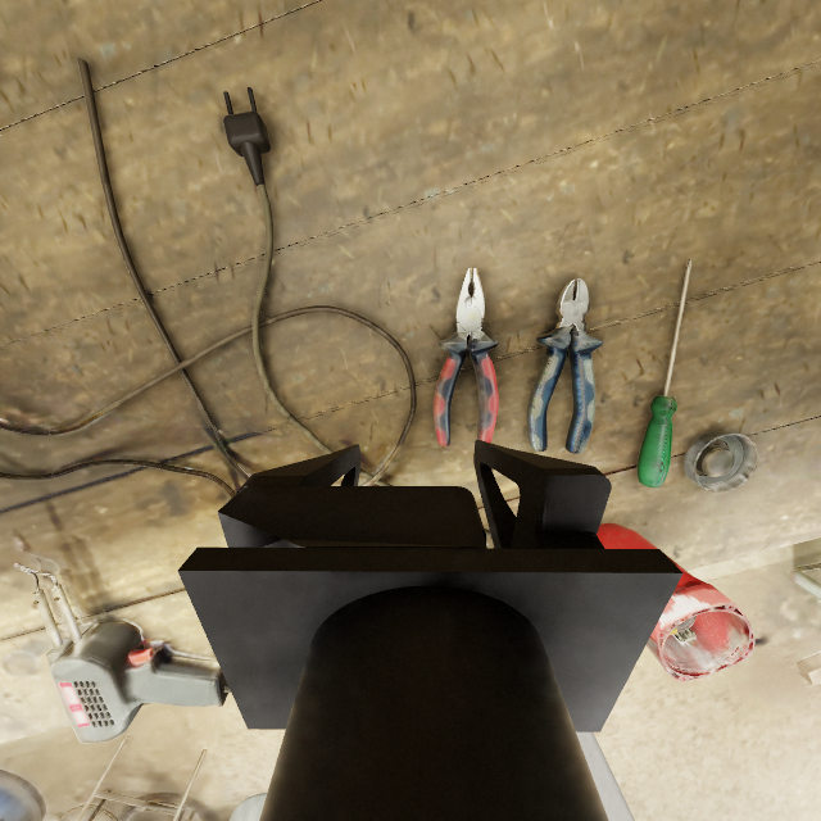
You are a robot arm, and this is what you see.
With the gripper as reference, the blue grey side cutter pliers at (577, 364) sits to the right.
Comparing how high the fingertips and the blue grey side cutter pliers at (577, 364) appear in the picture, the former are lower.
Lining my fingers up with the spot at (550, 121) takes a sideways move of 112 mm to the right.
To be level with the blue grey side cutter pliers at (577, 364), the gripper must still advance 114 mm.
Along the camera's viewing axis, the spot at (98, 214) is 249 mm out.
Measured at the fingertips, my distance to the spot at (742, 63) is 403 mm.
